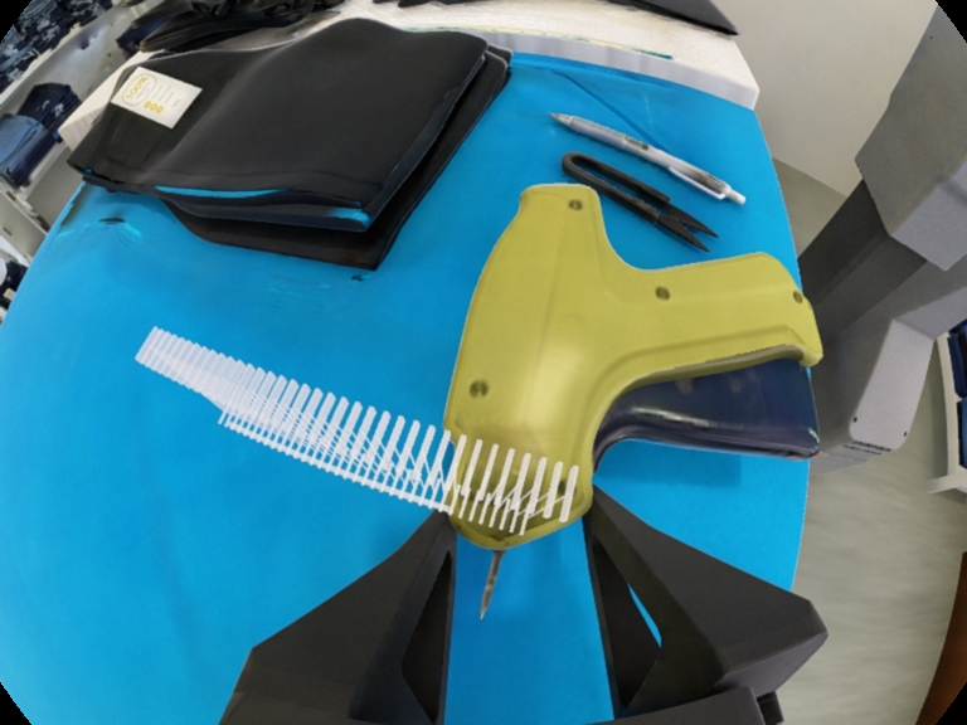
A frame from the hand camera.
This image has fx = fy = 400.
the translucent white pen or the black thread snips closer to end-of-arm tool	The black thread snips.
